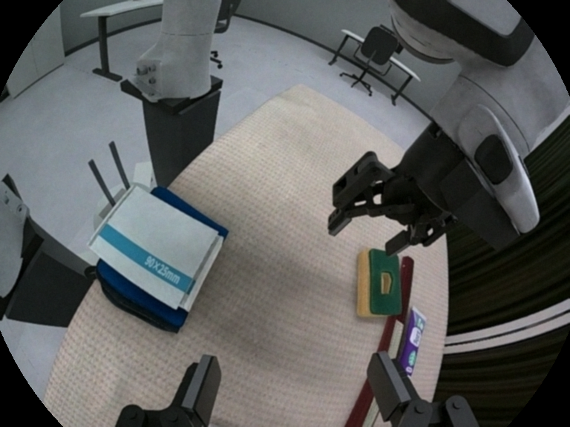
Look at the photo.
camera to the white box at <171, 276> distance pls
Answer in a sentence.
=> From the lens, the white box at <171, 276> is about 184 mm away.
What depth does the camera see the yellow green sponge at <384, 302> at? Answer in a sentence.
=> From the lens, the yellow green sponge at <384, 302> is about 274 mm away.
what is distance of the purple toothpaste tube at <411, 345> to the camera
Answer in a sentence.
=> The purple toothpaste tube at <411, 345> is at a depth of 260 mm.
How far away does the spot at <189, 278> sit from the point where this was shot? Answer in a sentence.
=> The spot at <189, 278> sits 191 mm from the camera.
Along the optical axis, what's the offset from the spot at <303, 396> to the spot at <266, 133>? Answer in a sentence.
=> Along the depth axis, the spot at <266, 133> lies beyond the spot at <303, 396> by 212 mm.
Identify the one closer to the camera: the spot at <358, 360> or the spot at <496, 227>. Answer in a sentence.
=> In this photo, of the spot at <358, 360> and the spot at <496, 227>, the one closer to the camera is the spot at <496, 227>.
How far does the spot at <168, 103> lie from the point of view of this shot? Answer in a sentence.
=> Along the camera's viewing axis, the spot at <168, 103> is 339 mm out.
